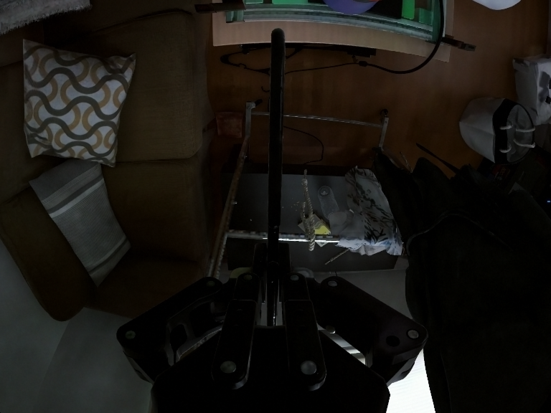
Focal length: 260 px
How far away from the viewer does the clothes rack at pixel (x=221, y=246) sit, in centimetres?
Maybe 58.9 centimetres.
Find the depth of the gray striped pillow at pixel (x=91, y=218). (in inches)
Around 37.5 inches.
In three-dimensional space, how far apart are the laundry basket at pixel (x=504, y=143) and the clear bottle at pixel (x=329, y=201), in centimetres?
About 99.0 centimetres.
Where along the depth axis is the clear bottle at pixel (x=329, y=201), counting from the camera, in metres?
I'd estimate 0.940 metres.
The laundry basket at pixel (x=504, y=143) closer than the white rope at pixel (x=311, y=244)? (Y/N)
N
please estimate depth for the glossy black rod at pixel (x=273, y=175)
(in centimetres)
12.5 centimetres, roughly.
